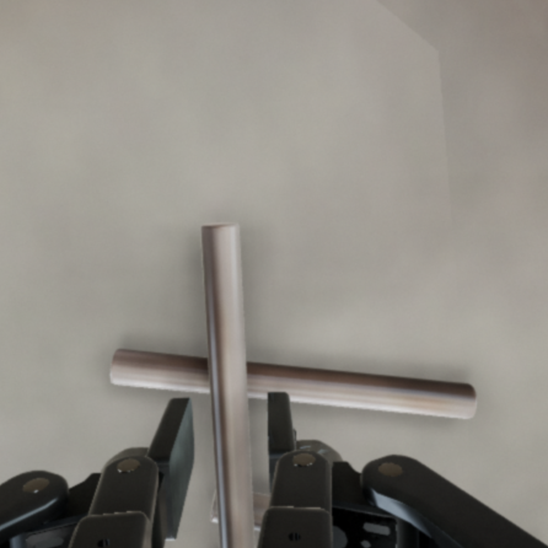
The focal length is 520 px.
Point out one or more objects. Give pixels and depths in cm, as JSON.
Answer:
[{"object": "metal shaft", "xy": [223, 290], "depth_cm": 15.8}]

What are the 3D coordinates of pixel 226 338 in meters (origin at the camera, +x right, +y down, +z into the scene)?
(-0.015, 0.020, 0.161)

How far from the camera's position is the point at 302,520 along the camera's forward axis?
0.091 metres

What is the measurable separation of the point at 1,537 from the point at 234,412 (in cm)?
7.7

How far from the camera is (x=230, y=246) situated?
0.514 feet

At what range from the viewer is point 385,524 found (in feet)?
0.349

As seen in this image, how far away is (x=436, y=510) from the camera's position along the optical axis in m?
0.098

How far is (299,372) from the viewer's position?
0.178m

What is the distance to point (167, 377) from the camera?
174mm

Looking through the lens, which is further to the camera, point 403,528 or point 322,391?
point 322,391

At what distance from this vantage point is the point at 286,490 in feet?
0.348

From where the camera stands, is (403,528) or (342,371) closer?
(403,528)

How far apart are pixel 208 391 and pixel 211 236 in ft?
0.182

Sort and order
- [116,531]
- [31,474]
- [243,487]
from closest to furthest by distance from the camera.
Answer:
[116,531]
[31,474]
[243,487]

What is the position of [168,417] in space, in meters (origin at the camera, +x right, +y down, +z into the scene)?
(-0.029, 0.040, 0.145)

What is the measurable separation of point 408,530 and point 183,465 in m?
0.063

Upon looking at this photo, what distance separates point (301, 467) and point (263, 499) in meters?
0.085

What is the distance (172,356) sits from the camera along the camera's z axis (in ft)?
0.582
